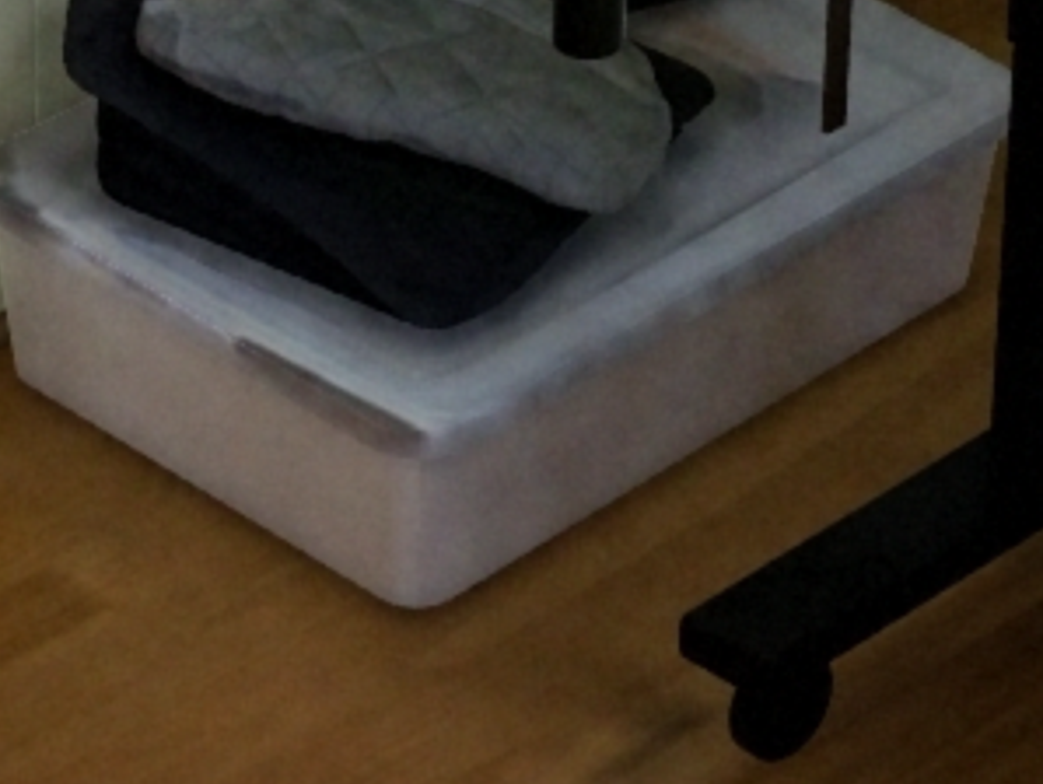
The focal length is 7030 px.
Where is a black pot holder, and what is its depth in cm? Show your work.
Location: (264, 197)
Edges: (63, 29), (505, 300)
Size in pixels = √((505 − 63)² + (300 − 29)²) = 518 px
True size ≈ 32.2 cm
Depth = focal length × true size ÷ size in pixels = 7030 × 32.2 ÷ 518 = 437.0 cm
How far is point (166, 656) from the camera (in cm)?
417.8
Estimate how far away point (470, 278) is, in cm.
421.8
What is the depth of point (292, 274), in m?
4.246
